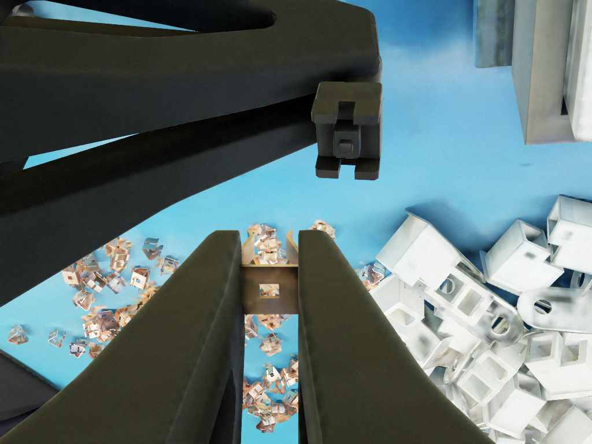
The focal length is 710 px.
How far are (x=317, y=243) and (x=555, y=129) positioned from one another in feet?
0.49

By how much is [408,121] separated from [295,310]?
0.629 feet

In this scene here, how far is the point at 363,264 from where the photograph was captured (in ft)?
1.04

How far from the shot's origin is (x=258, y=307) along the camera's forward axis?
0.261ft

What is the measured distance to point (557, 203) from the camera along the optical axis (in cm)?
27.7

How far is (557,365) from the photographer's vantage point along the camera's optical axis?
28.5 cm

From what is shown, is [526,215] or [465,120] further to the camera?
[526,215]

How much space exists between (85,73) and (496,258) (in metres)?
0.23

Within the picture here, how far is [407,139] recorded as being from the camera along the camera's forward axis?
0.27 meters

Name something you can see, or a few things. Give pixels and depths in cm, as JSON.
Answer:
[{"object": "copper clip", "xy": [290, 295], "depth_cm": 7.9}, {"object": "white housing", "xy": [417, 236], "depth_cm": 27.7}, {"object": "black plunger", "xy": [348, 122], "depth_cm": 9.2}]

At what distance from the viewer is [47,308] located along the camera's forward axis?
368 mm

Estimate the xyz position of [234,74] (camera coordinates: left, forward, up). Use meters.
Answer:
(0.008, 0.092, 0.019)

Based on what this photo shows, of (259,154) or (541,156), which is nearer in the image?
(259,154)

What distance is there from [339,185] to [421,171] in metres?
0.03

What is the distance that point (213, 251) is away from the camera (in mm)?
69

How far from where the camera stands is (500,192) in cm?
28.0

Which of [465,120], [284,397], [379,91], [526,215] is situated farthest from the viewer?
[284,397]

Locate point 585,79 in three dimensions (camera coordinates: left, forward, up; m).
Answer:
(-0.070, 0.173, 0.035)
